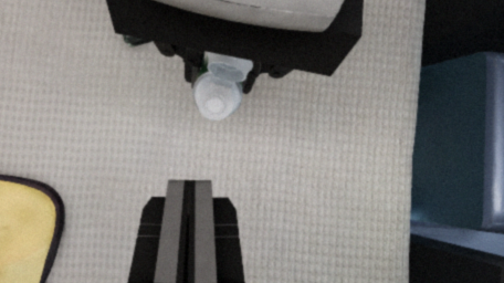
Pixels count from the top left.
Query: How far should I advance the hand so its fingertips are level with pixel (130,197)?
A. 0.609 metres
B. 0.362 metres
C. 0.215 metres
Result: C
Query: Which way is pixel (130,197) from the gripper, left or right?
A. right
B. left
Result: B
Query: For the next grasp on pixel (380,98), shift left or shift right?
A. left
B. right
Result: B
Query: How far is it, along the gripper's heading, from the fingertips to pixel (380,98)?
A. 0.517 metres
B. 0.300 metres
C. 0.892 metres
D. 0.174 metres
Result: B
